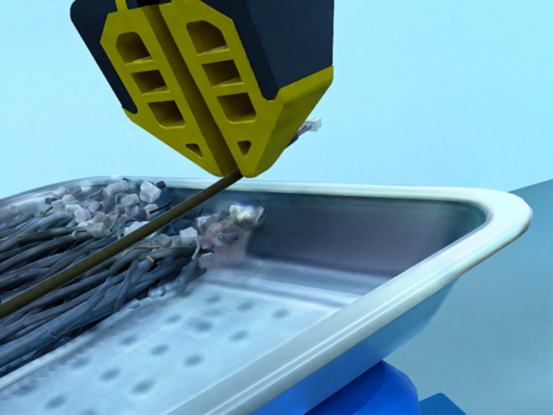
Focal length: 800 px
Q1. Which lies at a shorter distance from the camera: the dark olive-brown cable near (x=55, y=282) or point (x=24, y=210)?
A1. dark olive-brown cable near (x=55, y=282)

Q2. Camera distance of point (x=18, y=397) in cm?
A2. 24.6

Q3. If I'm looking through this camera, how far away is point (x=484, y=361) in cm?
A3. 118.4

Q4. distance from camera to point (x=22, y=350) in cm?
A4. 25.4

